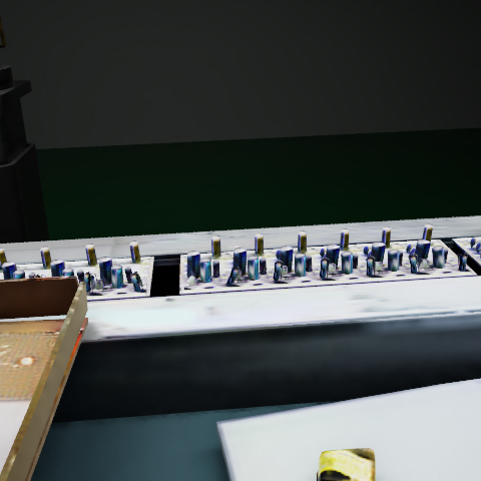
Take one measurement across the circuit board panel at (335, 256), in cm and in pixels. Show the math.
Real size ~ 19.9 cm
Edges: (180, 266), (449, 249)
Size in the image = sqrt((449 - 180)**2 + (266 - 249)**2) = 270 px
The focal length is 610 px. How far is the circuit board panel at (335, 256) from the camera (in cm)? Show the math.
Depth = focal length * real size / size in the image = 610 * 19.9 / 270 = 45.0 cm
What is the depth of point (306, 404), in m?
0.403
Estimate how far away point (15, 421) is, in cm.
29.3
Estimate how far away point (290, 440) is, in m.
0.344
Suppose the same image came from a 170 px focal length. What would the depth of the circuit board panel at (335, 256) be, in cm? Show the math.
Depth = focal length * real size / size in the image = 170 * 19.9 / 270 = 12.5 cm
